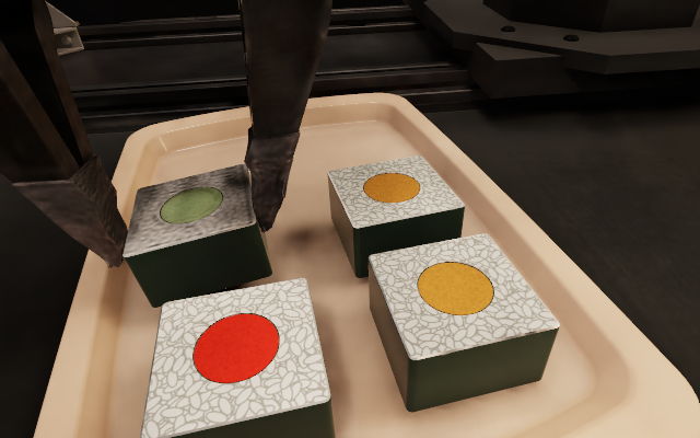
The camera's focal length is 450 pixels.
the green block at pixel [181, 245] observed depth (centimeters): 12.1
pixel [623, 361] observed depth (centimeters): 11.1
the sushi slice at pixel [461, 330] observed depth (centimeters): 10.2
pixel [209, 195] observed depth (centimeters): 13.8
pixel [533, 434] observed depth (centimeters): 10.1
